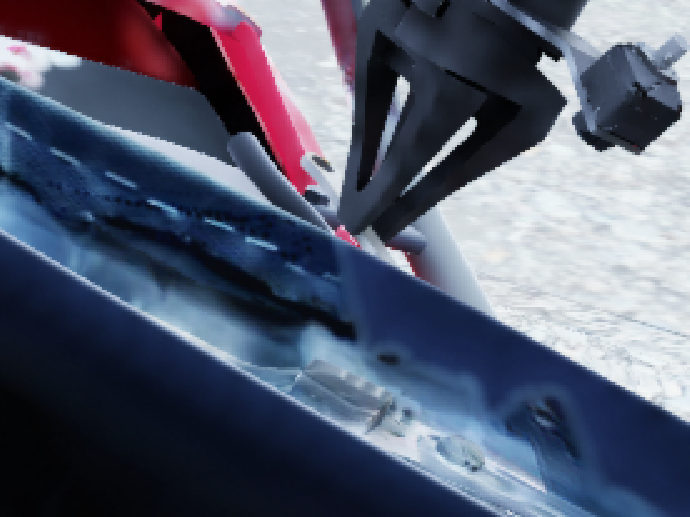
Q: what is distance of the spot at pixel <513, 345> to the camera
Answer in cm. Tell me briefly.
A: Maybe 92.6 cm.
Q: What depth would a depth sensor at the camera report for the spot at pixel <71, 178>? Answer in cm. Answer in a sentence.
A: The depth is 90.6 cm.
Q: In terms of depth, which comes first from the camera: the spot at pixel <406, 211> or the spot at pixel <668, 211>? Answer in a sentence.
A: The spot at pixel <406, 211> sits closer.
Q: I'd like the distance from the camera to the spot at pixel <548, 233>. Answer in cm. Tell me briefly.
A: Somewhere near 280.5 cm.
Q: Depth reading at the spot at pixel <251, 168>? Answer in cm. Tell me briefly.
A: 114.3 cm or so.
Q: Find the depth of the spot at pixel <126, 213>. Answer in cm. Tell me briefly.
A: Somewhere near 91.0 cm.
